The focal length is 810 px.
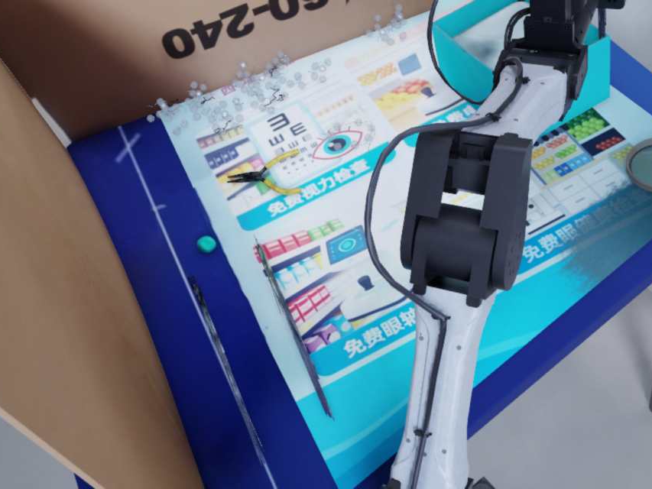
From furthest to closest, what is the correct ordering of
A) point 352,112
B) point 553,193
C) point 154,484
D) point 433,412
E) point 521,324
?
point 352,112
point 553,193
point 521,324
point 154,484
point 433,412

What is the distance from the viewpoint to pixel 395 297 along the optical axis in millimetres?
1049

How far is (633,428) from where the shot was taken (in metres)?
1.617

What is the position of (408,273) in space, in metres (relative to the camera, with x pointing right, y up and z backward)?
(0.109, -0.039, -1.066)

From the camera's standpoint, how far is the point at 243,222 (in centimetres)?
118.8

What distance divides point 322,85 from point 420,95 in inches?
6.60

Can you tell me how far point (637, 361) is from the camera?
1.697 meters

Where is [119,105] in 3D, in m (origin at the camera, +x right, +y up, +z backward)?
(-0.343, 0.231, -1.355)

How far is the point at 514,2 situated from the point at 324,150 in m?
0.366

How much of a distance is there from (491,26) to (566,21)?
1.273 ft

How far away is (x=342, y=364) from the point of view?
1.010m

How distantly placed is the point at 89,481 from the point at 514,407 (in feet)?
4.145

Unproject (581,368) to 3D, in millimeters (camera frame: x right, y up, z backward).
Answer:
(545, -265, -1718)

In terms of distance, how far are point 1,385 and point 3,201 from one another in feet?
0.881

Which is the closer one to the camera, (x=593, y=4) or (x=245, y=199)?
(x=593, y=4)

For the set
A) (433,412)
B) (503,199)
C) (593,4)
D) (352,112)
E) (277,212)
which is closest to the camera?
(503,199)

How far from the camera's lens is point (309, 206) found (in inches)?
46.32

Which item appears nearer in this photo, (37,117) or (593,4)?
(593,4)

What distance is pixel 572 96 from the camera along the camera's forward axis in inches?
32.09

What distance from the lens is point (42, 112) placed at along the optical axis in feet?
4.327

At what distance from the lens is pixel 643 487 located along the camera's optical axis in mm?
1546

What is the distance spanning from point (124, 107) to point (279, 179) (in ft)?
1.073

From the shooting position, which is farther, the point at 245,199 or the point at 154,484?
the point at 245,199
